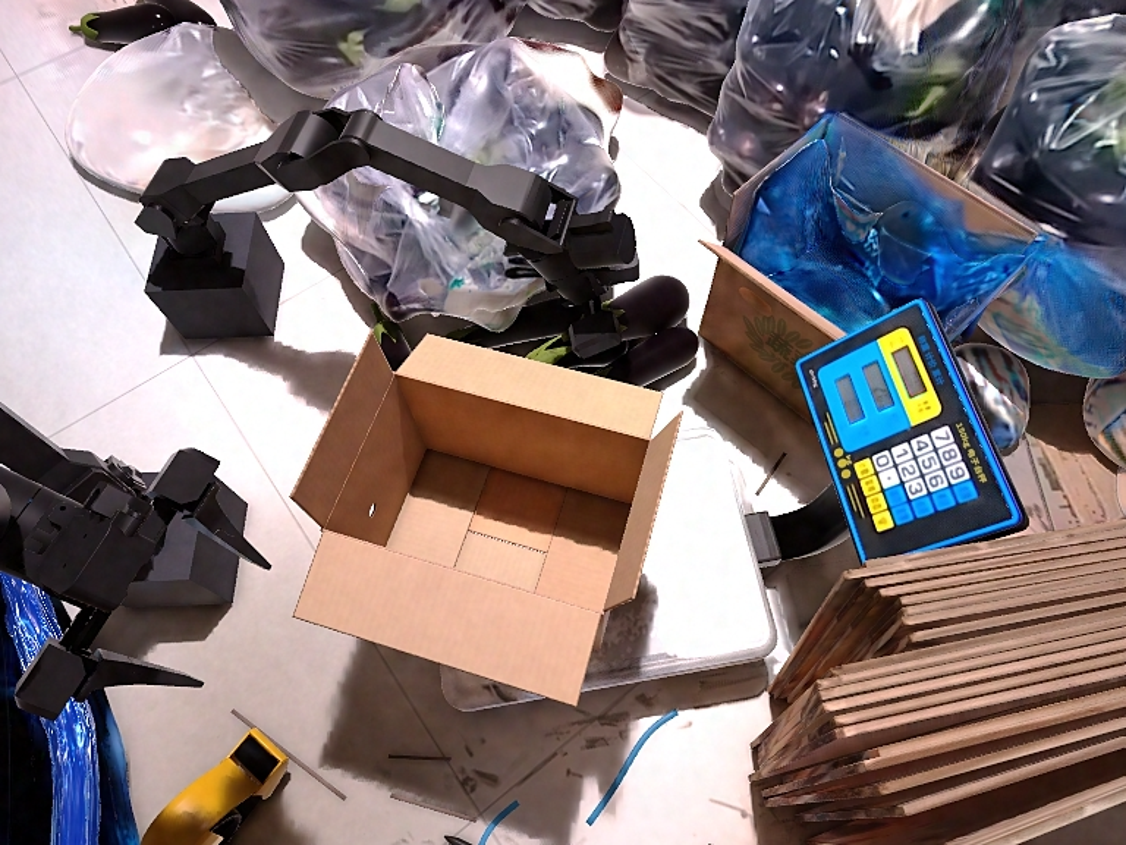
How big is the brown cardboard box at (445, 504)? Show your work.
Actual size ≈ 32.3 cm
Opposite edges: (303, 467), (646, 557)
Size in pixels = √((646 - 303)² + (557 - 467)²) = 355 px
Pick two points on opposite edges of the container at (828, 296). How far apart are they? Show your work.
Actual size ≈ 35.4 cm
Opposite edges: (760, 383), (931, 168)
Size in pixels = √((931 - 760)² + (383 - 168)²) = 275 px
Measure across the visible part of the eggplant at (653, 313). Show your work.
Actual size ≈ 7.7 cm
Opposite edges: (637, 284), (662, 330)
Size in pixels = √((662 - 637)² + (330 - 284)²) = 52 px
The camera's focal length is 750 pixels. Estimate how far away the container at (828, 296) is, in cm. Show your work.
Depth = focal length × actual size / size in pixels = 750 × 35.4 / 275 = 96.5 cm
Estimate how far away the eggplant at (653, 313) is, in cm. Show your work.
Depth = focal length × actual size / size in pixels = 750 × 7.7 / 52 = 111.1 cm
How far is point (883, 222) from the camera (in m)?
0.976
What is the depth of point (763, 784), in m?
0.898
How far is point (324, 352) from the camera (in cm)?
117.4
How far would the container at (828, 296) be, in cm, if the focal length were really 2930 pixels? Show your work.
Depth = focal length × actual size / size in pixels = 2930 × 35.4 / 275 = 377.2 cm
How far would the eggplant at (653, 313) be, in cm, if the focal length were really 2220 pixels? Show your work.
Depth = focal length × actual size / size in pixels = 2220 × 7.7 / 52 = 328.7 cm
